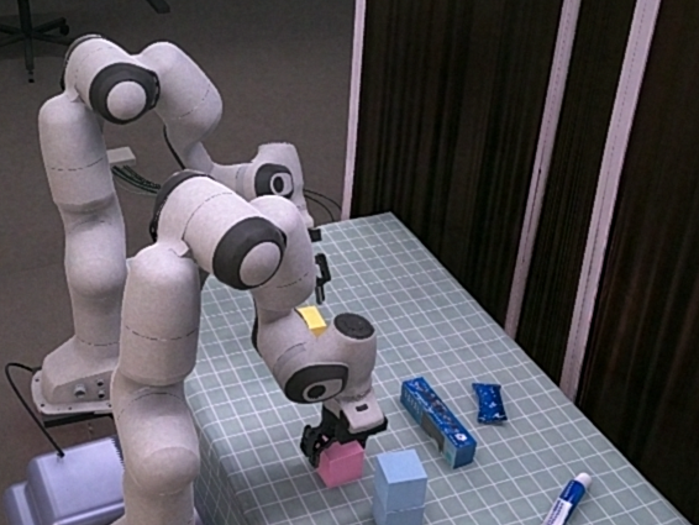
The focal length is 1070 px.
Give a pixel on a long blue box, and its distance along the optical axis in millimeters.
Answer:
(439, 424), 2044 millimeters

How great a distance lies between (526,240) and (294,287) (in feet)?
4.676

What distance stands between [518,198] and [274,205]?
1412mm

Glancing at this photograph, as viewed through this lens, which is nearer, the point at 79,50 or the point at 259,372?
the point at 79,50

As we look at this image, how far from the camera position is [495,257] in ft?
9.579

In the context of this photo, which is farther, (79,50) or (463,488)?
(463,488)

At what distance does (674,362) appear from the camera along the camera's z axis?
2.347 m

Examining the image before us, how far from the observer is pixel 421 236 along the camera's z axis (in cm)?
286.0

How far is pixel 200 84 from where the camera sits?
6.122 feet

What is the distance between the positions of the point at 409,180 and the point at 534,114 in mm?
352

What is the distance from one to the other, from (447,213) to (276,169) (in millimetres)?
866

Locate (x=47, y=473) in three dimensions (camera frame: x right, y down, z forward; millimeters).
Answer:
(-549, 384, 1907)

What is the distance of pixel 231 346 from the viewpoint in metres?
2.290

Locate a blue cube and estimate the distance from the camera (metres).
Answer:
[390, 470], 1.815 metres

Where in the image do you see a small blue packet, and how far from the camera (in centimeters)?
(495, 407), 213.6 centimeters

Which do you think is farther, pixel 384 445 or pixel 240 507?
pixel 384 445

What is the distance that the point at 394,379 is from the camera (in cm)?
222.9

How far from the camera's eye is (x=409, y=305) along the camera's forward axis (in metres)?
2.449

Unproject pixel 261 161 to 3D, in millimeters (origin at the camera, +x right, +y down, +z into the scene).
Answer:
(-172, -197, 2068)

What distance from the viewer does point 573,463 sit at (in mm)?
2053
